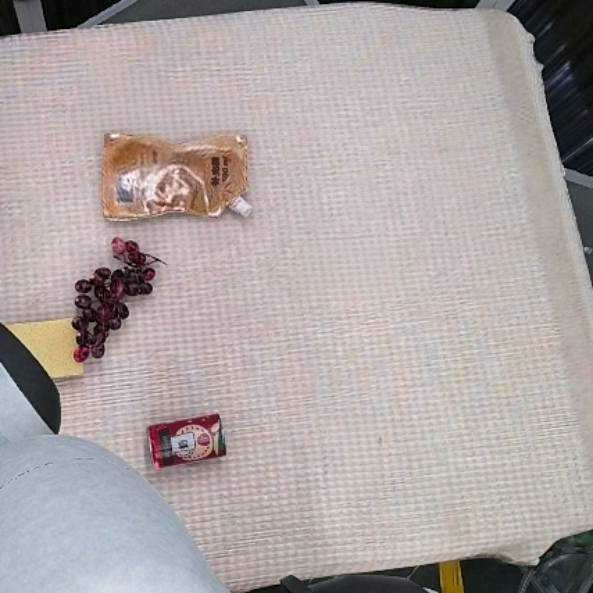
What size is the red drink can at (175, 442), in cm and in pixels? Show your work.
Physical size ~ 8.5 cm
Edge pixels: (148, 447), (223, 434)
Apparent size = sqrt((223 - 148)**2 + (447 - 434)**2) = 76 px
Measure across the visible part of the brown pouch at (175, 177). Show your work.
Physical size ~ 18.4 cm
Edge pixels: (101, 177), (247, 177)
Apparent size = 247 - 101 = 146 px
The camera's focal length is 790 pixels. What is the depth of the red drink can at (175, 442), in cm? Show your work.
Distance = focal length * physical size / apparent size = 790 * 8.5 / 76 = 88.4 cm
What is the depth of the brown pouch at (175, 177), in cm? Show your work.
Distance = focal length * physical size / apparent size = 790 * 18.4 / 146 = 99.6 cm
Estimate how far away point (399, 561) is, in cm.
91.7
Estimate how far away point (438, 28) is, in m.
1.096
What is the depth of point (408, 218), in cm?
102.2
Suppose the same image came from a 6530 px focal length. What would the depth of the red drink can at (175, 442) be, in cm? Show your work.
Distance = focal length * physical size / apparent size = 6530 * 8.5 / 76 = 730.3 cm
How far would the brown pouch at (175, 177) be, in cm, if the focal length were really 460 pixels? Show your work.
Distance = focal length * physical size / apparent size = 460 * 18.4 / 146 = 58.0 cm
